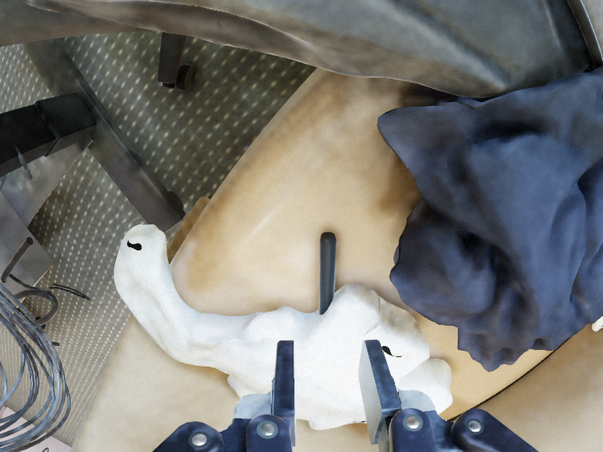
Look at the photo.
Question: camera distance: the spot at pixel (x=74, y=21) less than the spot at pixel (x=369, y=52)? Return a boolean.
Answer: false

Question: Is the spot at pixel (x=442, y=314) located more distant from the camera compared to the black pen at (x=326, y=277)? Return a boolean.
Answer: false

Question: Which has more distance from the camera: the spot at pixel (x=291, y=49) or the spot at pixel (x=170, y=282)?
Answer: The spot at pixel (x=170, y=282) is further away.

Question: Estimate depth: the spot at pixel (x=246, y=370). I need it in millimeters.
Answer: Looks like 214mm.

Question: How far is the spot at pixel (x=500, y=260) from me, looking through this camera in millimeters?
Answer: Close to 150mm.

